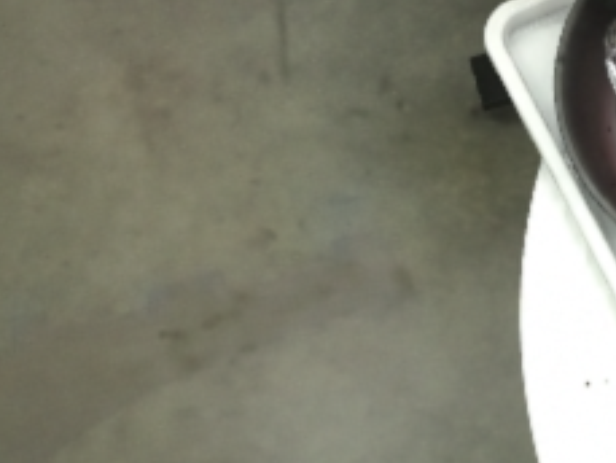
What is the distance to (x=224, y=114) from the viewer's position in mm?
1990

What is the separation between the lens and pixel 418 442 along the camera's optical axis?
1788 millimetres

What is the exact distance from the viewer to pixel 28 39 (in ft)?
6.86

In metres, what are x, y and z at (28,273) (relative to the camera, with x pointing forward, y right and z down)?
(1.968, -0.362, 0.053)

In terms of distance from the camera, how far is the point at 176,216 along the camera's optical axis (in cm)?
195.3

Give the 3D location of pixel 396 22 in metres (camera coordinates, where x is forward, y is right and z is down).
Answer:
(1.986, 0.119, -0.281)

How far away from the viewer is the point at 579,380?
105.1 cm

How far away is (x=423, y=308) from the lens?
6.047ft

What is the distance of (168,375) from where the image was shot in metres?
1.88

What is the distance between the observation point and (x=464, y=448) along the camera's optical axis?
1774mm

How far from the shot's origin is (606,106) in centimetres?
110.9

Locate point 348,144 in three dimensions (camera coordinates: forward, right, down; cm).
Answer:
(193.9, 5.3, -11.4)
